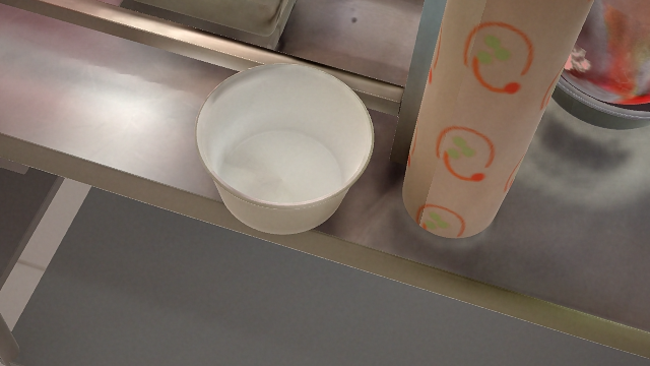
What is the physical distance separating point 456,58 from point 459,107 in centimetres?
4.1

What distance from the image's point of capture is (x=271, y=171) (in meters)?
0.771

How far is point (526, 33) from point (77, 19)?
435mm

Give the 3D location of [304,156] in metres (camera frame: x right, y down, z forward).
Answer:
(-0.018, -0.024, 0.782)

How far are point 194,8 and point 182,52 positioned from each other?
0.193 feet

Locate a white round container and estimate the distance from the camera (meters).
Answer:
(261, 142), 0.787 meters

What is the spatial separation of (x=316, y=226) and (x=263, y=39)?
198mm

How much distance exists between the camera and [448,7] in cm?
56.9

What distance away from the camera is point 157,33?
2.545 feet

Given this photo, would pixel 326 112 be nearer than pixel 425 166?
No

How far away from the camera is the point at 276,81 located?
29.75 inches

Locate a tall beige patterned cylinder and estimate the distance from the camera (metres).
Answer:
(463, 179), 0.664 metres

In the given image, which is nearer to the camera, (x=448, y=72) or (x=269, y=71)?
(x=448, y=72)

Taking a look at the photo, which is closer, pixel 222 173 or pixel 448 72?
pixel 448 72

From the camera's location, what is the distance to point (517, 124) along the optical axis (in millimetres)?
609

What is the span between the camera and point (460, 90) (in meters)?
0.592

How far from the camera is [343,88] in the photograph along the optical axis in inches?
29.05

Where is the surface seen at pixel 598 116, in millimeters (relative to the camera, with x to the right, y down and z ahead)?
(244, -59, 788)

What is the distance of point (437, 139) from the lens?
0.647 metres
